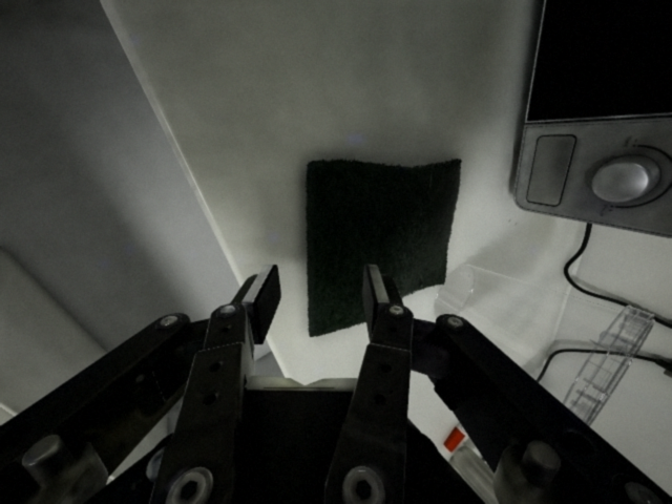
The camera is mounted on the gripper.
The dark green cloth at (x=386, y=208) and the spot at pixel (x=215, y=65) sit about 11.4 cm from each other.
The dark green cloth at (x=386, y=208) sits 16.4 cm from the camera.
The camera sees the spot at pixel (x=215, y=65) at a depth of 11.2 cm.
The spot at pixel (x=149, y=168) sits 26.1 cm from the camera.
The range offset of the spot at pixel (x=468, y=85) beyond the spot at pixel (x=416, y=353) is 10.7 cm.
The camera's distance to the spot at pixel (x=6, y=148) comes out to 20.9 cm.
